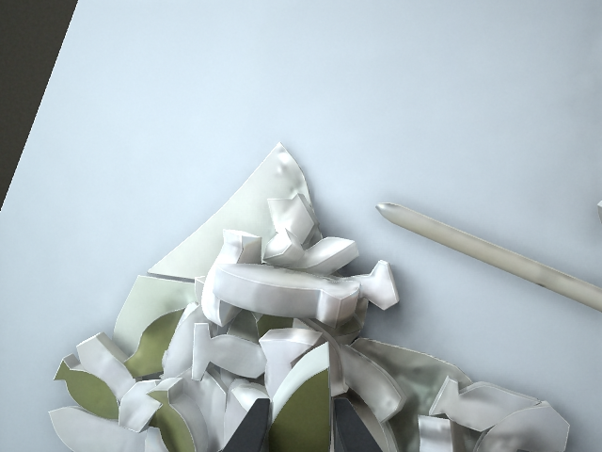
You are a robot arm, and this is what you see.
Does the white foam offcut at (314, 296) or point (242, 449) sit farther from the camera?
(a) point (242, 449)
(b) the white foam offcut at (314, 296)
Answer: b
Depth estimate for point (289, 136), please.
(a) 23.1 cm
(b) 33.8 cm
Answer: a
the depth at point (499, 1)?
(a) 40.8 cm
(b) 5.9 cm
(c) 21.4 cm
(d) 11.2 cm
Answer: c
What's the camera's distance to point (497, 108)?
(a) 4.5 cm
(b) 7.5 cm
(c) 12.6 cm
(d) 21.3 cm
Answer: d
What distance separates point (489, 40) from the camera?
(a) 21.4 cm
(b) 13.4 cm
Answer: a
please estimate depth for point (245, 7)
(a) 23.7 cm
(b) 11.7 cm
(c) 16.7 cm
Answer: a
